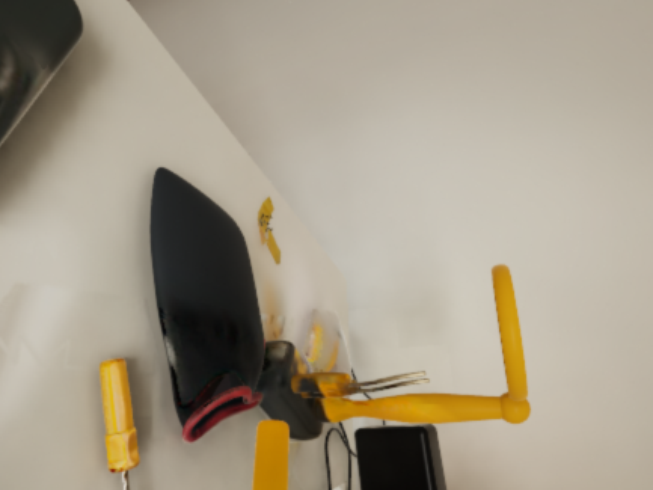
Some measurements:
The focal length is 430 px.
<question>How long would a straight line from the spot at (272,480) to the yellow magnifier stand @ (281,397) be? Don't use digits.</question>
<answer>twenty centimetres</answer>
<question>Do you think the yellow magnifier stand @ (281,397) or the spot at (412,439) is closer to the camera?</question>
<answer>the spot at (412,439)</answer>
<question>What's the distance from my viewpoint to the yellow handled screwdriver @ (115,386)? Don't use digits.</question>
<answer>nineteen centimetres</answer>
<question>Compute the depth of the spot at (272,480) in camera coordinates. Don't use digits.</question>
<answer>thirteen centimetres</answer>
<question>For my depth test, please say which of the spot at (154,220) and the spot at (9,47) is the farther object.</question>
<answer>the spot at (154,220)</answer>
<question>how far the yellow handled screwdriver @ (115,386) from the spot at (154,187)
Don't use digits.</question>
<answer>twelve centimetres</answer>
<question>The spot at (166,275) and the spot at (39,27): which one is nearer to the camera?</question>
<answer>the spot at (39,27)</answer>
